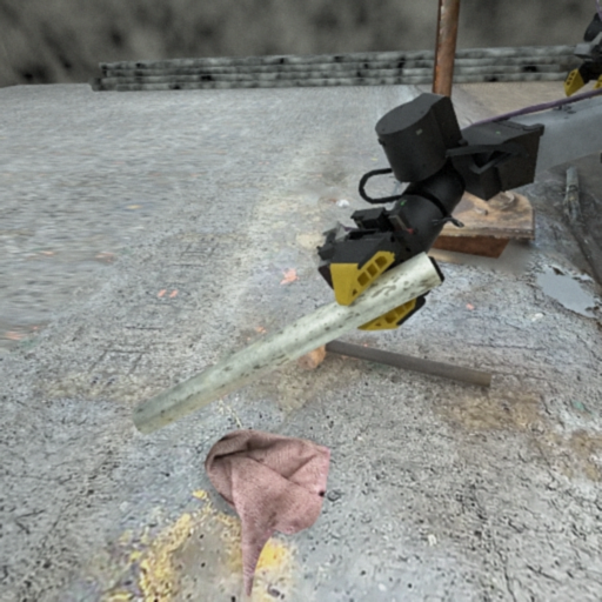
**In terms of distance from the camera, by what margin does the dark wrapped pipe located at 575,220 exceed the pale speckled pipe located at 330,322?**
Approx. 699 millimetres

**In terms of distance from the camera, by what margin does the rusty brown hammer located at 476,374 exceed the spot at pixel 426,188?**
Approx. 182 millimetres

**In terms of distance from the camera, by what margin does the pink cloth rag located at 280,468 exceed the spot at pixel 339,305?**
Approx. 105 millimetres

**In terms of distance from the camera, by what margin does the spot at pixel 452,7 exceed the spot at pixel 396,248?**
Approx. 452 millimetres

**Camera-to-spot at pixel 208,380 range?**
Approx. 441 millimetres

